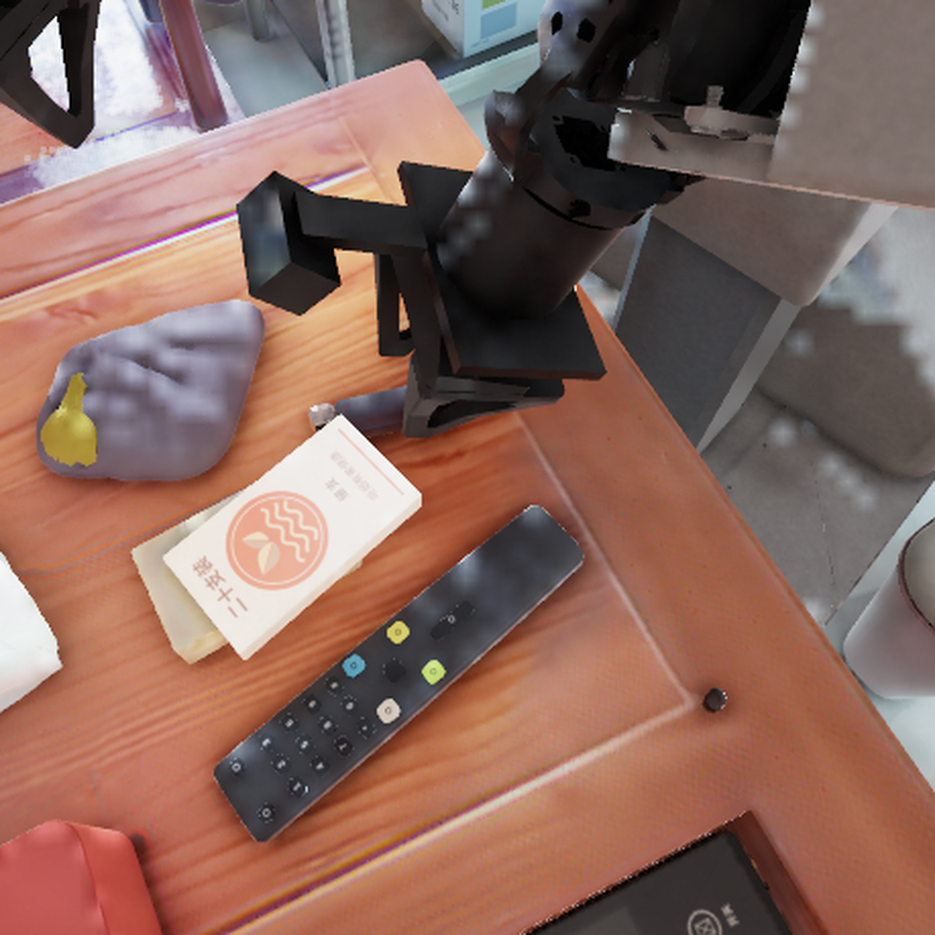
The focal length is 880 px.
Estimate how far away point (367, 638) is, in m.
0.377
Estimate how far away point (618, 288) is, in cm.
103.3
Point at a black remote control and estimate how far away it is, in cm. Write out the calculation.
Position in the image: (392, 679)
Edges: (234, 810), (563, 528)
Apparent span = sqrt((563 - 234)^2 + (810 - 528)^2) = 433 px
Actual span: about 17.8 cm
Distance from the camera = focal length * actual span / apparent span = 880 * 17.8 / 433 = 36.2 cm
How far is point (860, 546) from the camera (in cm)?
86.9
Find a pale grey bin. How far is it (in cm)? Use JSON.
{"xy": [897, 644], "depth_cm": 89.4}
